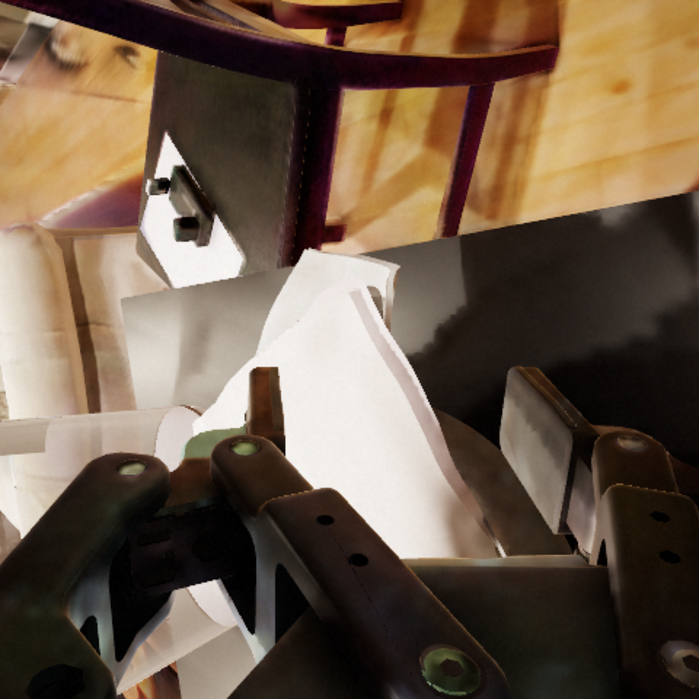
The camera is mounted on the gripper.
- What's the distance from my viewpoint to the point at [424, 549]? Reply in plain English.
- It's 20.1 centimeters away.
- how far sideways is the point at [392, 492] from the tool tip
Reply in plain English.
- Just about 0.5 centimeters to the right.
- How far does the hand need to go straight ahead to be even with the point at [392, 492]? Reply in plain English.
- Close to 1.7 centimeters.
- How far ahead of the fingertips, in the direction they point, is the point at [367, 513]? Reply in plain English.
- The point at [367, 513]: 2.4 centimeters.
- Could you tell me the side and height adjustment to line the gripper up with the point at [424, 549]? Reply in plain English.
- Translate 1.3 centimeters to the right and 5.0 centimeters down.
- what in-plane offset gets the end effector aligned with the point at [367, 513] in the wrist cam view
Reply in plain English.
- Correction is 0.0 centimeters to the left and 4.8 centimeters down.
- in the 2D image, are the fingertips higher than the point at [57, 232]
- No.
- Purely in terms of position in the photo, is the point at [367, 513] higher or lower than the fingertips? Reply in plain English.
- The point at [367, 513] is lower in the photo.
